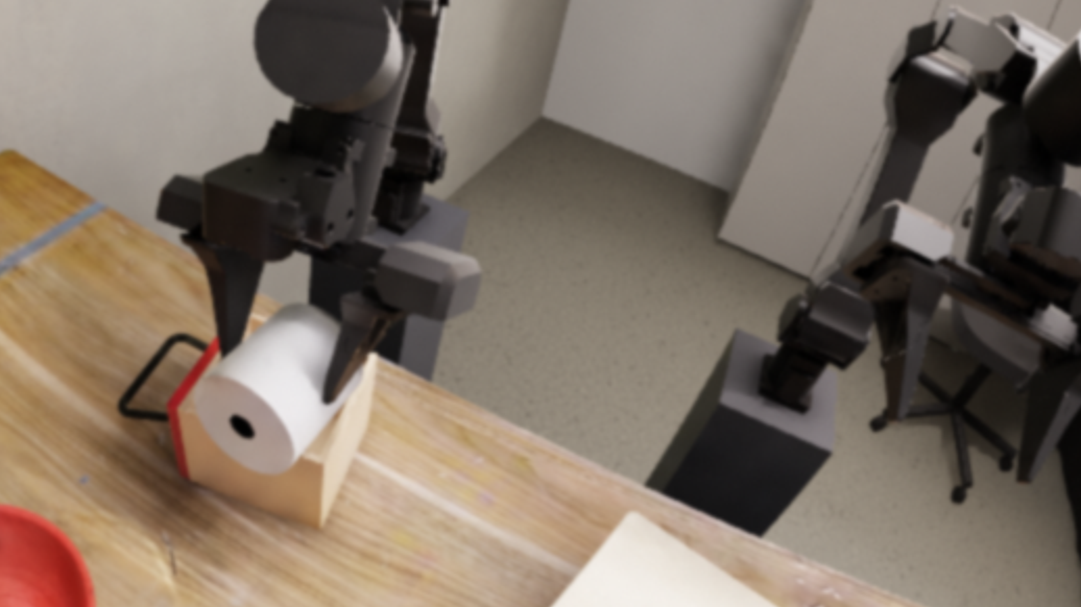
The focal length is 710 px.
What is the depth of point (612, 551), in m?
0.41
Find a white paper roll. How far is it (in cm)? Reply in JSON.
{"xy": [257, 399], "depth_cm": 35.9}
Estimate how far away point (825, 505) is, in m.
1.67
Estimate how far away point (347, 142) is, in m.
0.35
